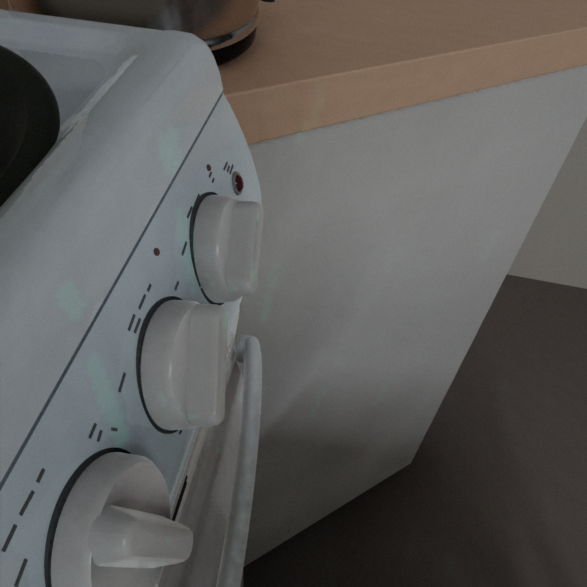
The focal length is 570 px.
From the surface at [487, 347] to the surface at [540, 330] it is 18.2 centimetres.
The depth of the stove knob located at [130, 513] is 17.1 centimetres.
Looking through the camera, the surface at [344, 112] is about 40.4 centimetres away.
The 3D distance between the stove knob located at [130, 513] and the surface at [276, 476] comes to 67.6 centimetres.
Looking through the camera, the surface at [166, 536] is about 18.4 centimetres away.
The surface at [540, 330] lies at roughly 152.8 centimetres from the camera.
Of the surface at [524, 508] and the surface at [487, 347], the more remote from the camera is the surface at [487, 347].
